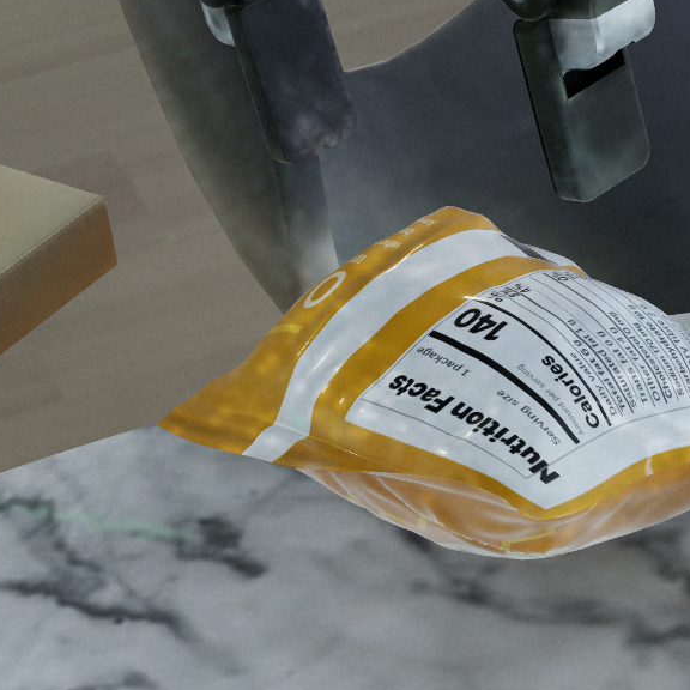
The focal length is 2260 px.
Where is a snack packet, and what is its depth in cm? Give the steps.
Location: (530, 399)
Edges: (471, 553), (587, 275)
Size in pixels = sqrt((587 - 471)^2 + (553 - 275)^2) = 301 px
Physical size ≈ 6.5 cm
Distance from the camera = focal length * physical size / size in pixels = 2260 * 6.5 / 301 = 48.8 cm
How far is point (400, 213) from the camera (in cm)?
118.6
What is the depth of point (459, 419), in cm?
45.2
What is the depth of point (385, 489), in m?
0.47
